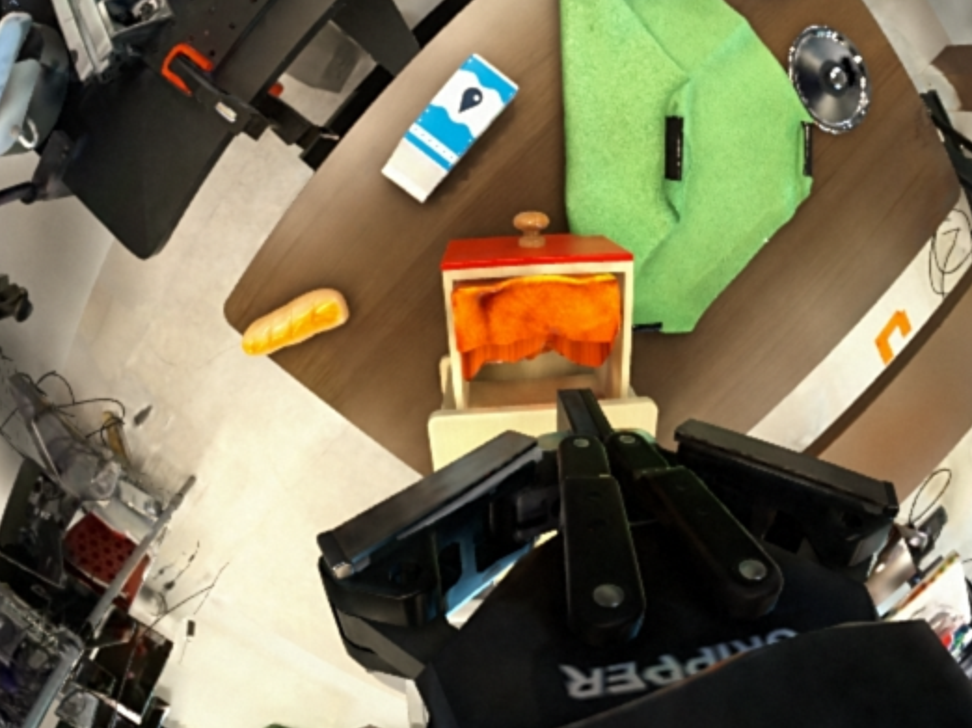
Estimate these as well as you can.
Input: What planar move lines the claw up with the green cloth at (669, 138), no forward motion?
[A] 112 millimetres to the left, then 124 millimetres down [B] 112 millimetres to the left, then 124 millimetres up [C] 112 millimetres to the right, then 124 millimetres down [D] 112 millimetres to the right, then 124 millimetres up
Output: D
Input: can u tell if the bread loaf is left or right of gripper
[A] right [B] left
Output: B
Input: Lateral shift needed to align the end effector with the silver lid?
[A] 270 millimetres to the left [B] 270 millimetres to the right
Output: B
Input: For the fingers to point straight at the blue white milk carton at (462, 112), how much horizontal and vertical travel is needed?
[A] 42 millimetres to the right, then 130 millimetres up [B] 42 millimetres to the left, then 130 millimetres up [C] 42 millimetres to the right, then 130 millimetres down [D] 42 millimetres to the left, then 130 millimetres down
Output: B
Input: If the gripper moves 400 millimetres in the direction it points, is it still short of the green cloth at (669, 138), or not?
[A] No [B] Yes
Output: A
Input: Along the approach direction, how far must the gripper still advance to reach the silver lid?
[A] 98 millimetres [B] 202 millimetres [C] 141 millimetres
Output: B
